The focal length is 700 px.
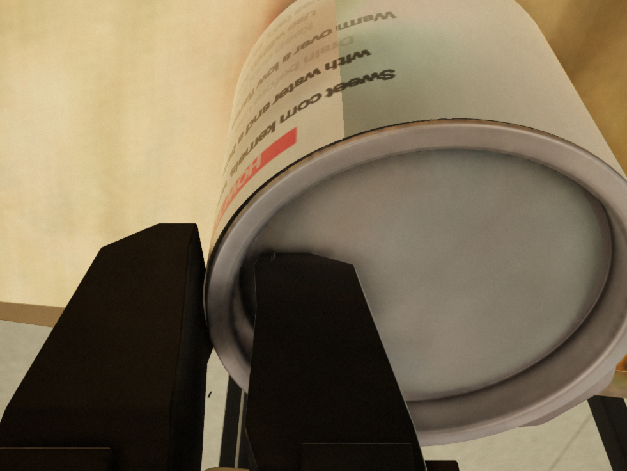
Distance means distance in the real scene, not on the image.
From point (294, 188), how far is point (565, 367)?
0.058 m

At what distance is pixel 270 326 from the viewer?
0.279 ft

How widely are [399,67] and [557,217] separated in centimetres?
3.1

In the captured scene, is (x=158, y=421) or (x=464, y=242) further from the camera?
(x=464, y=242)

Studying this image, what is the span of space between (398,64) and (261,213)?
1.06 inches

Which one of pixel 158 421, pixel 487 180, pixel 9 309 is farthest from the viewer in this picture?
pixel 9 309

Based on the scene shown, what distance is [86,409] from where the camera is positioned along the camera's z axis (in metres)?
0.074

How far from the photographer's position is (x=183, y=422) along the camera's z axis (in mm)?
81

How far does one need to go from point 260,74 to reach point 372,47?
2.4 centimetres

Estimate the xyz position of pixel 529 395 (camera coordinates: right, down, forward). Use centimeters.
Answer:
(3.6, 2.7, 11.6)

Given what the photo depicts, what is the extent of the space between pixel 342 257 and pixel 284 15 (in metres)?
0.048

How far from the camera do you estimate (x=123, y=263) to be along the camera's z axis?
90mm

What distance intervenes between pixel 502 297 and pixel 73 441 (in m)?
0.066

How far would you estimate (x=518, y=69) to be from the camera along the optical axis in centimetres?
9.5

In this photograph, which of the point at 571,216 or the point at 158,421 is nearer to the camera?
the point at 158,421

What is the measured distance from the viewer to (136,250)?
92mm

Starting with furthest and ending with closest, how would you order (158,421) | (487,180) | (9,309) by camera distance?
(9,309) > (487,180) > (158,421)

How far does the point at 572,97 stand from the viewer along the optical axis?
3.92 inches

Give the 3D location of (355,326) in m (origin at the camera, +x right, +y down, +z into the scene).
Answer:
(0.005, 0.011, 0.085)

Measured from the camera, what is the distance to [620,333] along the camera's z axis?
0.103 meters

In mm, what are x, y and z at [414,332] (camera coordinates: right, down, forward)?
(16, 16, 113)

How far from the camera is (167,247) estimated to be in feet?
0.303

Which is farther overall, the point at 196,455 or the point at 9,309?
the point at 9,309
